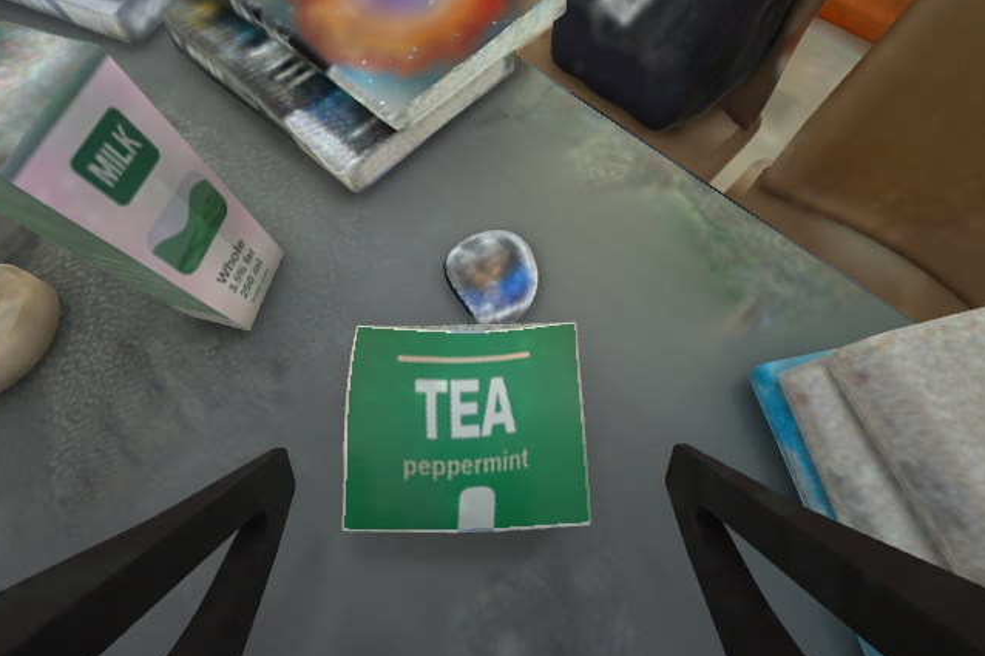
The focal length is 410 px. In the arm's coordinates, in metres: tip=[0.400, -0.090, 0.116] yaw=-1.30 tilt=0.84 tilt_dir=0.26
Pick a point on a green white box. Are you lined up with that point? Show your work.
Green white box: at (443, 426)
Where the gripper would land if lowered vertically: (478, 469)
Offset right in the picture ≈ -0.012 m
Offset up in the picture ≈ 0.015 m
Picture right, in the arm's axes = (cos(yaw), sin(yaw)) = (cos(-1.30), sin(-1.30)) = (0.267, -0.964)
Picture up, in the arm's axes = (-sin(yaw), cos(yaw)) = (0.964, 0.267)
Move = offset right * picture right + offset up * picture up = -0.012 * (0.267, -0.964) + 0.015 * (0.964, 0.267) = (0.011, 0.016) m
New position = tip + move = (0.400, -0.090) + (0.011, 0.016) = (0.411, -0.074) m
Length of the move = sqrt(0.011^2 + 0.016^2) = 0.019 m
Lined up (within 0.02 m)? 0.019 < 0.02, so yes
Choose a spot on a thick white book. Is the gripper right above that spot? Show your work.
Thick white book: at (815, 395)
Where the gripper would land if lowered vertically: (478, 469)
Offset right in the picture ≈ 0.145 m
Offset up in the picture ≈ 0.030 m
Picture right, in the arm's axes = (cos(yaw), sin(yaw)) = (cos(-1.30), sin(-1.30)) = (0.267, -0.964)
Picture up, in the arm's axes = (-sin(yaw), cos(yaw)) = (0.964, 0.267)
Move = offset right * picture right + offset up * picture up = 0.145 * (0.267, -0.964) + 0.030 * (0.964, 0.267) = (0.068, -0.132) m
New position = tip + move = (0.400, -0.090) + (0.068, -0.132) = (0.468, -0.222) m
Length of the move = sqrt(0.068^2 + (-0.132)^2) = 0.148 m
Lined up (within 0.02 m)? 0.148 >= 0.02, so no
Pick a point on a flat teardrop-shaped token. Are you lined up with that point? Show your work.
Flat teardrop-shaped token: at (487, 269)
Where the gripper would land if lowered vertically: (478, 469)
Offset right in the picture ≈ 0.008 m
Offset up in the picture ≈ 0.118 m
Picture right, in the arm's axes = (cos(yaw), sin(yaw)) = (cos(-1.30), sin(-1.30)) = (0.267, -0.964)
Picture up, in the arm's axes = (-sin(yaw), cos(yaw)) = (0.964, 0.267)
Move = offset right * picture right + offset up * picture up = 0.008 * (0.267, -0.964) + 0.118 * (0.964, 0.267) = (0.116, 0.024) m
New position = tip + move = (0.400, -0.090) + (0.116, 0.024) = (0.516, -0.066) m
Length of the move = sqrt(0.116^2 + 0.024^2) = 0.118 m
Lined up (within 0.02 m)? 0.118 >= 0.02, so no
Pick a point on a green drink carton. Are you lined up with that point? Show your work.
Green drink carton: at (34, 142)
Where the gripper would land if lowered vertically: (478, 469)
Offset right in the picture ≈ -0.127 m
Offset up in the picture ≈ 0.088 m
Picture right, in the arm's axes = (cos(yaw), sin(yaw)) = (cos(-1.30), sin(-1.30)) = (0.267, -0.964)
Picture up, in the arm's axes = (-sin(yaw), cos(yaw)) = (0.964, 0.267)
Move = offset right * picture right + offset up * picture up = -0.127 * (0.267, -0.964) + 0.088 * (0.964, 0.267) = (0.051, 0.146) m
New position = tip + move = (0.400, -0.090) + (0.051, 0.146) = (0.451, 0.056) m
Length of the move = sqrt(0.051^2 + 0.146^2) = 0.155 m
Lined up (within 0.02 m)? 0.155 >= 0.02, so no
